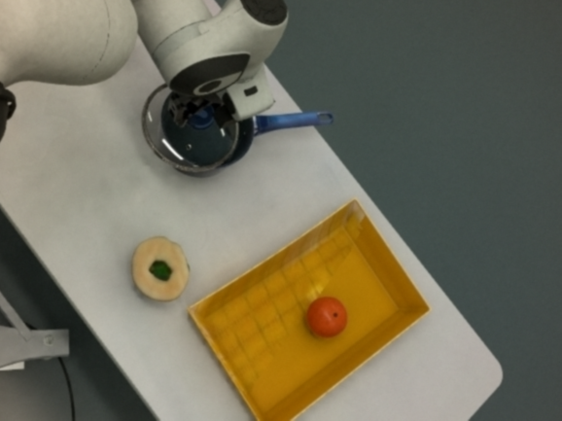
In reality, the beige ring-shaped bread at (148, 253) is 0.1m wide.
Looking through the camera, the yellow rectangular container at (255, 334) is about 1.3m away.
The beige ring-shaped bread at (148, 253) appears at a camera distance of 1.2m.
